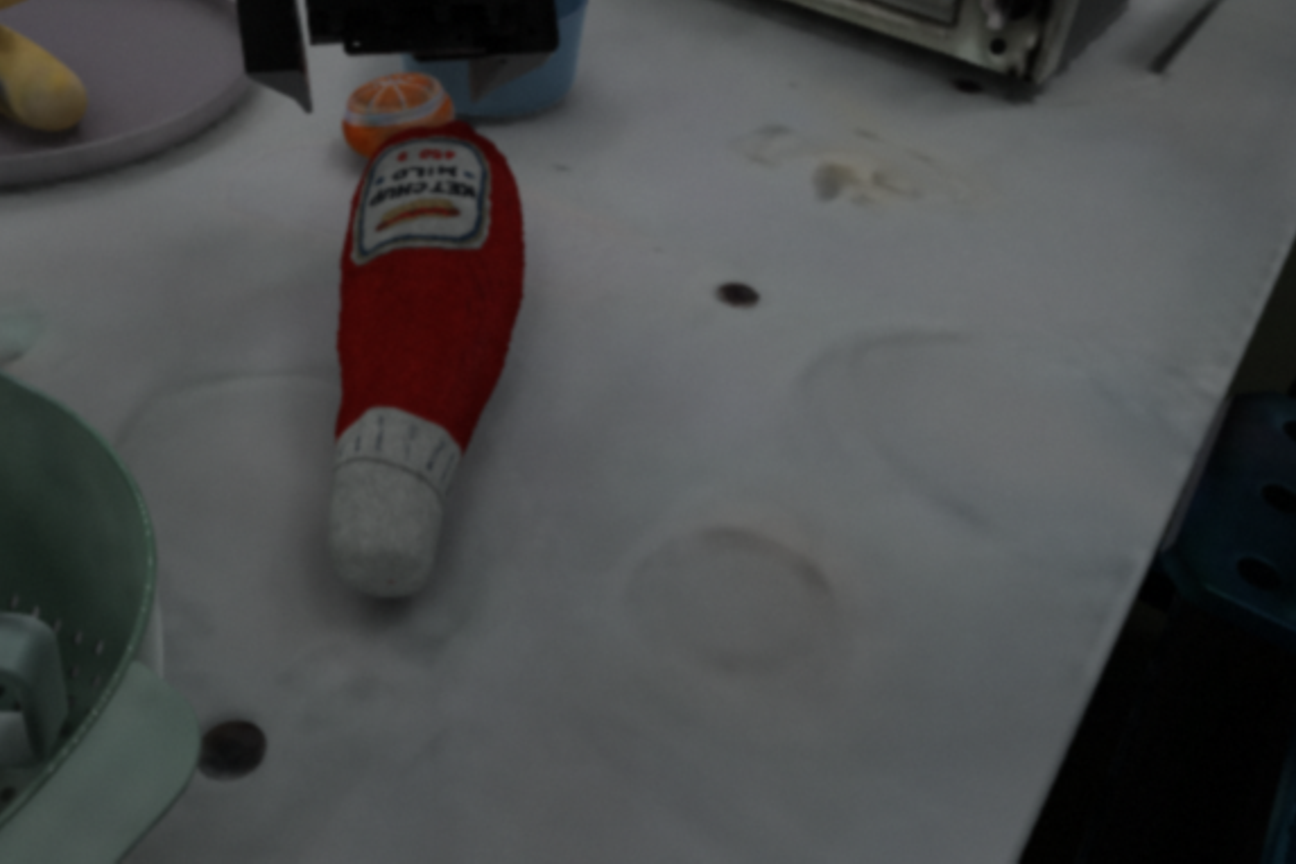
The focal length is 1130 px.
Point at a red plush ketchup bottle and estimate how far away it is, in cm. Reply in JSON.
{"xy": [412, 424], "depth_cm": 38.1}
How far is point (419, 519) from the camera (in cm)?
36.1
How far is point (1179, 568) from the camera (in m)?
0.41
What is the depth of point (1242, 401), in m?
0.48
